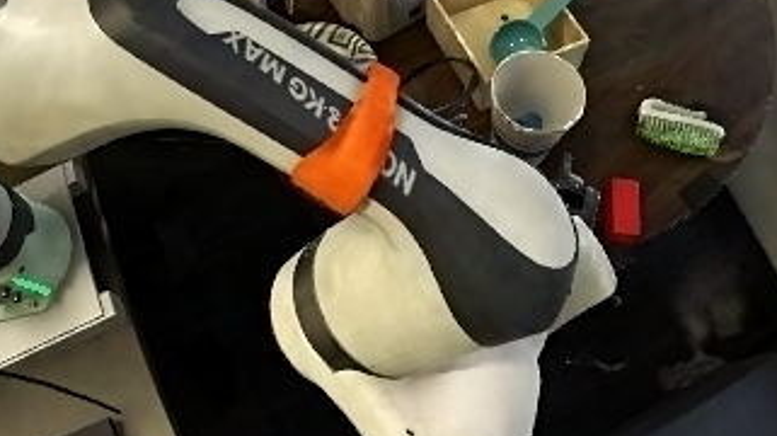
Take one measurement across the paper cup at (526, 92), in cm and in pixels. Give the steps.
Actual span ≈ 8.9 cm
Edges: (491, 92), (585, 92)
Apparent span = 585 - 491 = 94 px
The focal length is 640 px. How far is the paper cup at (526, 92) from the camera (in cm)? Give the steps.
Distance = focal length * actual span / apparent span = 640 * 8.9 / 94 = 60.6 cm
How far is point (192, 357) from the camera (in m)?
1.56
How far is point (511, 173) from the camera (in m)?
0.29
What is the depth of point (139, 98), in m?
0.23
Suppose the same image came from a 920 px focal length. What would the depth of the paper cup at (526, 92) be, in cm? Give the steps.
Distance = focal length * actual span / apparent span = 920 * 8.9 / 94 = 87.1 cm
